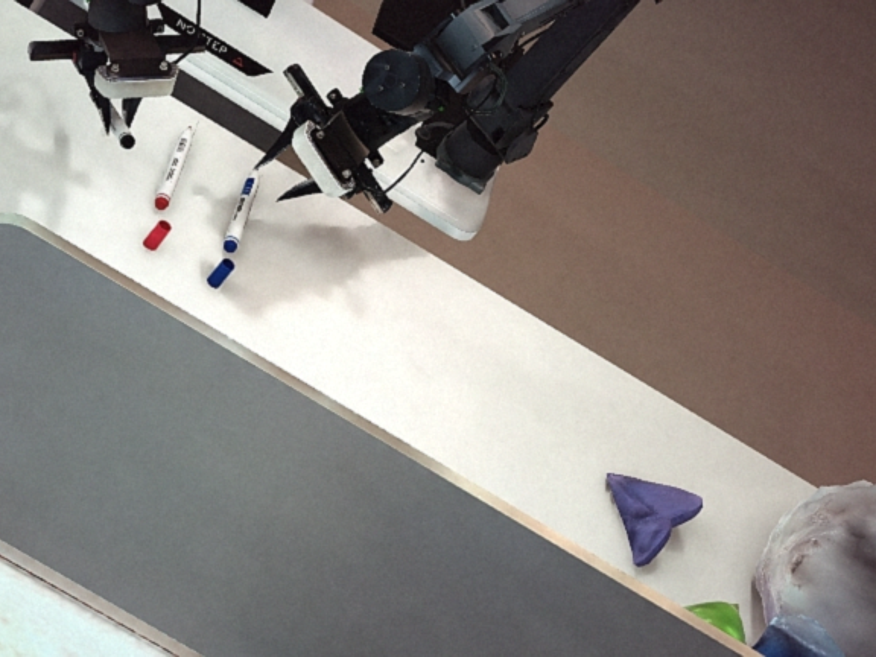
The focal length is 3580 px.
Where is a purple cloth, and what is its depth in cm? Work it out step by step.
Pixel: (637, 508)
Edges: (622, 520), (699, 496)
Size in the image = sqrt((699 - 622)^2 + (520 - 496)^2) = 81 px
True size: about 8.2 cm
Distance from the camera = focal length * true size / size in the image = 3580 * 8.2 / 81 = 362.4 cm
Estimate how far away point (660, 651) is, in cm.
307.8
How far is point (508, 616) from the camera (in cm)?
308.5
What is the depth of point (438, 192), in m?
3.828
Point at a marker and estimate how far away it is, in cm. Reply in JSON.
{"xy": [250, 189], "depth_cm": 363.7}
